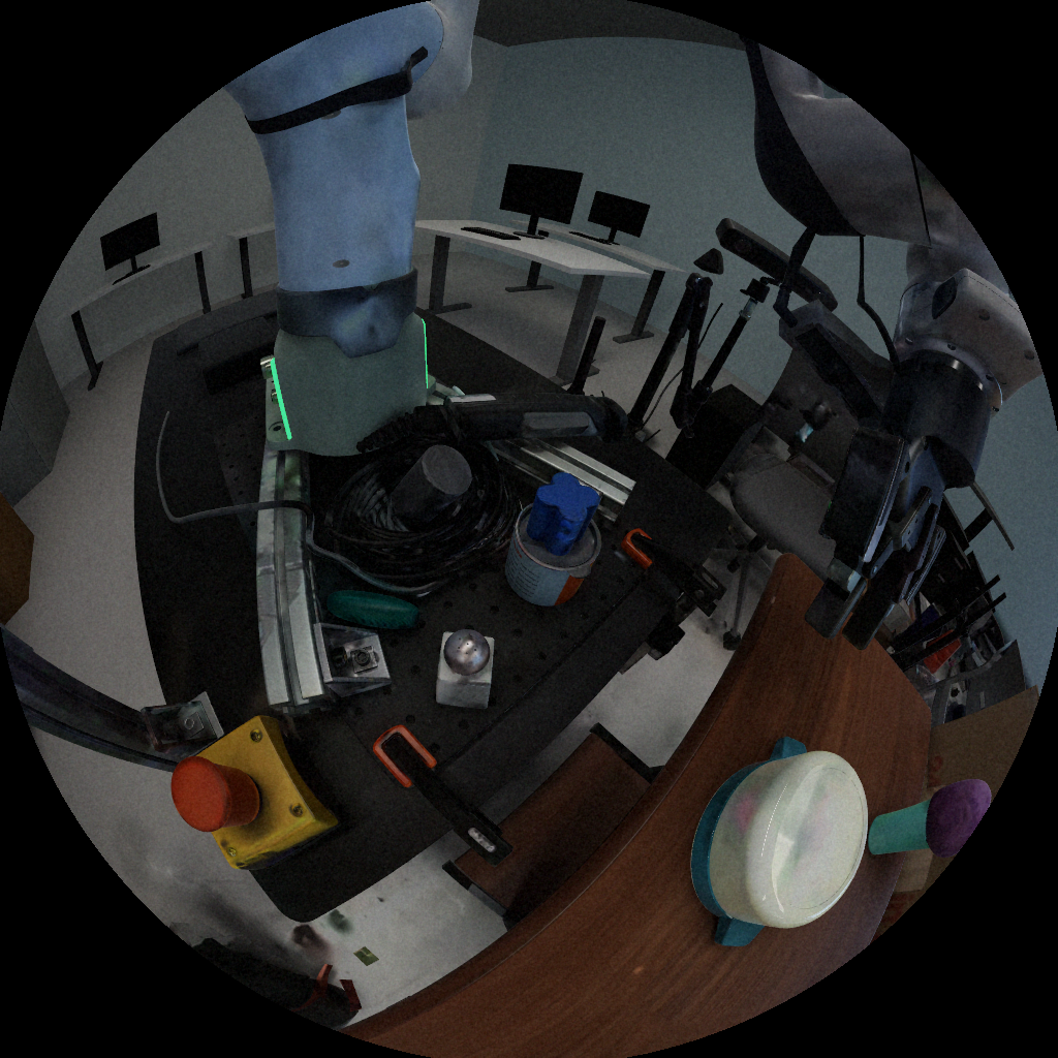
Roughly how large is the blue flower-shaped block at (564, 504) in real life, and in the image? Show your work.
True size ≈ 5.2 cm
Opposite edges: (544, 545), (577, 478)
Size in the image = √((577 - 544)² + (545 - 478)²) = 75 px
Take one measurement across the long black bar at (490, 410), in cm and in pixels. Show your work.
True size ≈ 4.3 cm
Opposite edges: (490, 393), (492, 441)
Size in the image = √((492 - 490)² + (441 - 393)²) = 48 px
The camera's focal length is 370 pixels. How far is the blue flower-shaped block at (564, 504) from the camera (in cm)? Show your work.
Distance from the camera = focal length · true size / size in the image = 370 · 5.2 / 75 = 25.7 cm
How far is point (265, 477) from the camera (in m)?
0.26
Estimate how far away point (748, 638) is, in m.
0.27
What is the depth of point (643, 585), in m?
0.33
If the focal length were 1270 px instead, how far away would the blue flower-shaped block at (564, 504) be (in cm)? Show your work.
Distance from the camera = focal length · true size / size in the image = 1270 · 5.2 / 75 = 88.1 cm
